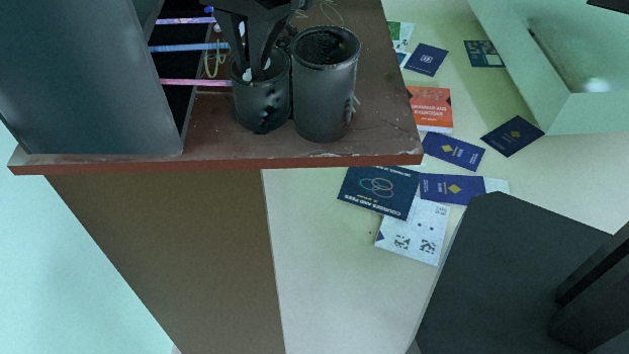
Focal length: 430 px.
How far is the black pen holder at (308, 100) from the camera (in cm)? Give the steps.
Actual span ≈ 12.3 cm
Edge pixels: (228, 73), (354, 87)
Apparent span = √((354 - 228)² + (87 - 73)²) = 127 px
Depth = focal length · actual span / apparent span = 430 · 12.3 / 127 = 41.6 cm
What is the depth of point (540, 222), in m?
1.22
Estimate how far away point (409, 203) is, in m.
1.58
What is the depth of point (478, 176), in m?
1.63
